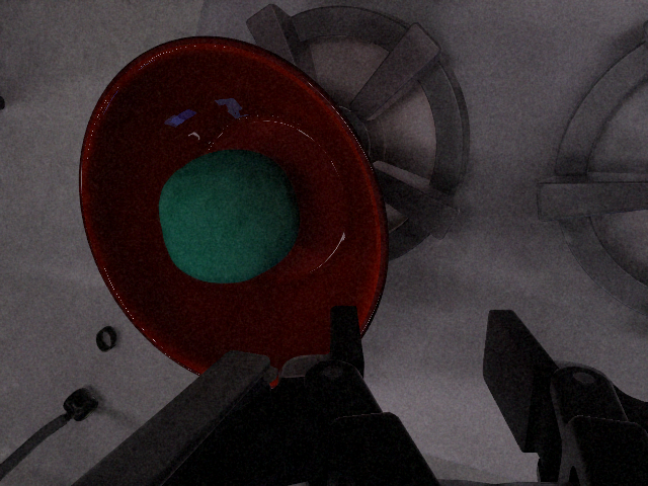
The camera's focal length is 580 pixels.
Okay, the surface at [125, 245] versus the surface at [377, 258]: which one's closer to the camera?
The surface at [377, 258]
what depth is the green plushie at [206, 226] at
0.249 m
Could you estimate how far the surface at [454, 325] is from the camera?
0.307 m
